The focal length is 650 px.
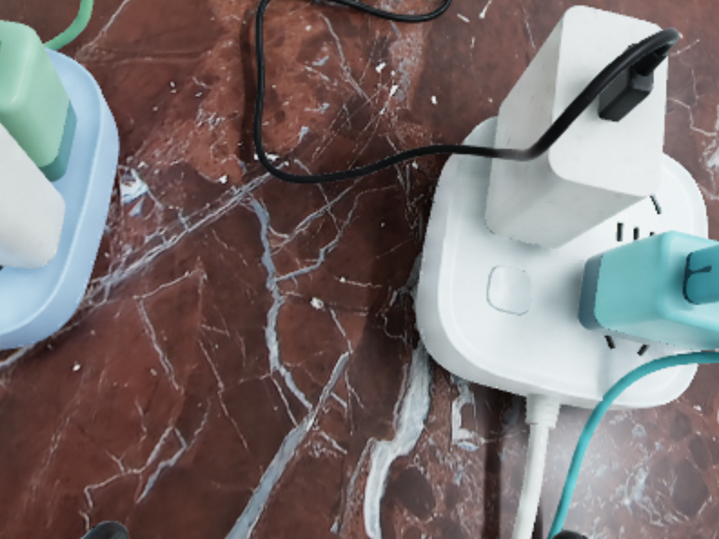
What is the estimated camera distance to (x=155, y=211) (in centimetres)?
23.6

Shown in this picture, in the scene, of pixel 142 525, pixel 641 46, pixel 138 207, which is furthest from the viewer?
pixel 138 207

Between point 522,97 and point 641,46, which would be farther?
point 522,97

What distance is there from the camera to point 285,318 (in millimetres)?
236

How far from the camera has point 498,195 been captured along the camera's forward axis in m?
0.211

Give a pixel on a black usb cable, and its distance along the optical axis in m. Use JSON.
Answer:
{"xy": [630, 55], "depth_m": 0.134}

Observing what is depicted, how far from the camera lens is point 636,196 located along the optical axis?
6.75 inches

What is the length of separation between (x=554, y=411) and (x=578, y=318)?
0.107 feet

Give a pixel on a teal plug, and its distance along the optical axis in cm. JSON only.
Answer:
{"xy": [698, 296], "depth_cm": 17.3}

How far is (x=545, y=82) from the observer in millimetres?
184

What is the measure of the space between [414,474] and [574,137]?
12.8cm

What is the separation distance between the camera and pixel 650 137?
17.5 centimetres

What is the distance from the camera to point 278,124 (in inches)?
9.92

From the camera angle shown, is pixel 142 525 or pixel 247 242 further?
pixel 247 242

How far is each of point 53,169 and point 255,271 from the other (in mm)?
76

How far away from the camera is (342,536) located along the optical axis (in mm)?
223

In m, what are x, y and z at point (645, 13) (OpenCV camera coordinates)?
(0.131, -0.118, 0.296)

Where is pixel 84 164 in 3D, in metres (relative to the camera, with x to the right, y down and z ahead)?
(-0.087, -0.033, 0.204)

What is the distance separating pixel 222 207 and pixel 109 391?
75 millimetres
